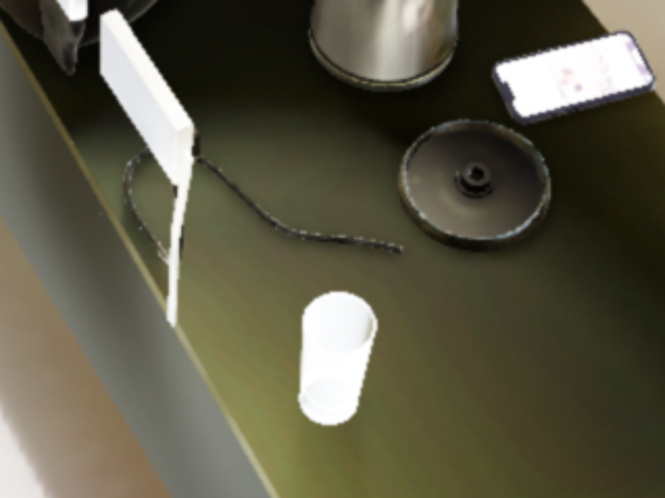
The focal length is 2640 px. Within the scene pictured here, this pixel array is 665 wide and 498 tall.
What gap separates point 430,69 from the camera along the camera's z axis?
107.26 inches

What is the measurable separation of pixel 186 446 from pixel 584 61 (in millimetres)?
598

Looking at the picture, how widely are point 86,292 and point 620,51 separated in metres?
0.670

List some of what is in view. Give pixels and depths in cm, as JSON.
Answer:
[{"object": "clear drinking glass", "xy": [322, 382], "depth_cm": 244.2}, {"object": "smartphone", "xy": [620, 69], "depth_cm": 275.9}, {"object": "kettle", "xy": [382, 42], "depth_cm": 266.9}]

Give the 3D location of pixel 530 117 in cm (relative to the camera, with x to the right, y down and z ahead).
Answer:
(20.2, -13.4, 271.6)

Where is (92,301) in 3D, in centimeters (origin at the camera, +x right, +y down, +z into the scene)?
(-27.1, 5.9, 298.3)

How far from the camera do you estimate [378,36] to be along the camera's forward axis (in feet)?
8.739

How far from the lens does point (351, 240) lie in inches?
103.20

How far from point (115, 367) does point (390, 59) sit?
0.553 metres

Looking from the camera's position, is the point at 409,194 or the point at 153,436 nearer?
the point at 409,194

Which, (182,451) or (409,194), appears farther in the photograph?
(182,451)

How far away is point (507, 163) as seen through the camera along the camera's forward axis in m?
2.681

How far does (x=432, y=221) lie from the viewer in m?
2.635

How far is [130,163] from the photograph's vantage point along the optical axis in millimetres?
2645

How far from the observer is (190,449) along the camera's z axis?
2861 millimetres

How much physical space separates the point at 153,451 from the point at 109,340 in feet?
0.452

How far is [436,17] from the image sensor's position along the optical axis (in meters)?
2.671
